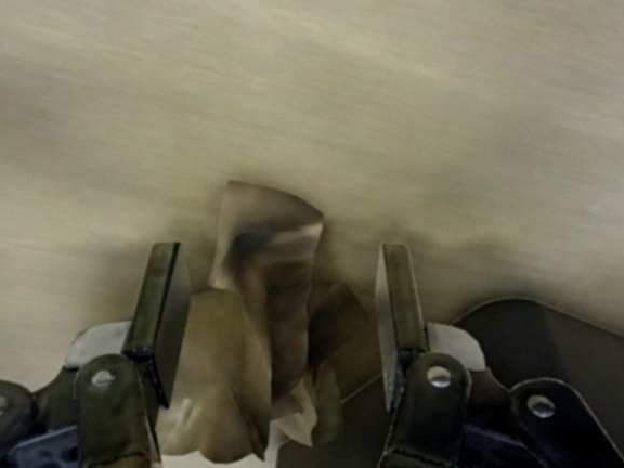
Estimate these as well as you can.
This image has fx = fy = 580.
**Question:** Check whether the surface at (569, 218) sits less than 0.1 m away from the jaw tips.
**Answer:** yep

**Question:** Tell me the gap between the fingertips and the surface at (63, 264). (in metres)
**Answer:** 0.068 m

